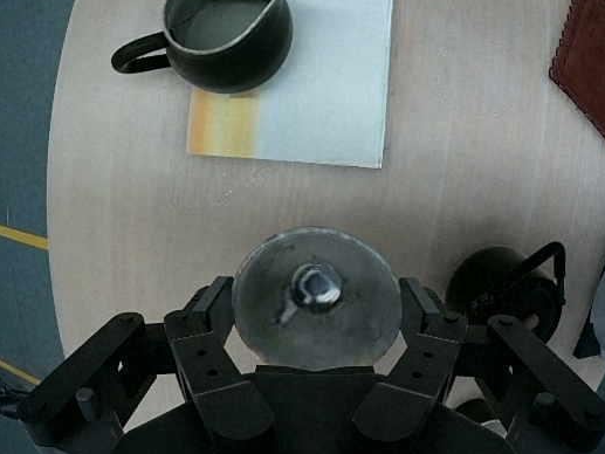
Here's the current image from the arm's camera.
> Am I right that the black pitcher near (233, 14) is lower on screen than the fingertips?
No
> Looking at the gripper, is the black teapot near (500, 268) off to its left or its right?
Right
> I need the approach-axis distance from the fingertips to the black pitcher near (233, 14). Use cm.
About 10 cm
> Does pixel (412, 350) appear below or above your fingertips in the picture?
Below
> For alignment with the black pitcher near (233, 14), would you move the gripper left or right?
Left
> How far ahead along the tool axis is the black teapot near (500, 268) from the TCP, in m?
About 0.07 m
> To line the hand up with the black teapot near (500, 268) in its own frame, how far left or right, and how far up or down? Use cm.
14 cm right, 2 cm down
